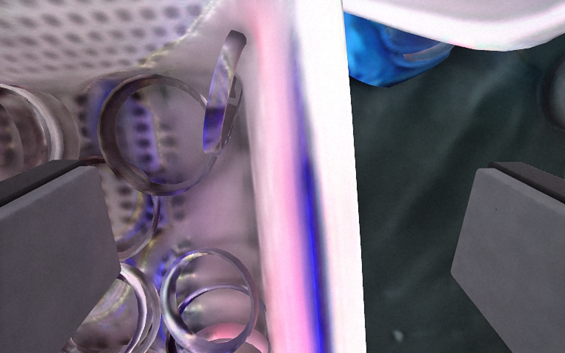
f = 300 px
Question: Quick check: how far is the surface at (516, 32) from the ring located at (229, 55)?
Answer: 5.2in

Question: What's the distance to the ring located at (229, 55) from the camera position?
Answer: 5.2in or so.

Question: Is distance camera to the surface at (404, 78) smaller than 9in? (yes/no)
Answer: Yes

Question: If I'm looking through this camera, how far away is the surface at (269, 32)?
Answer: Maybe 4.5in.

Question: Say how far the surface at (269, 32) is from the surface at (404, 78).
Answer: 4.5in

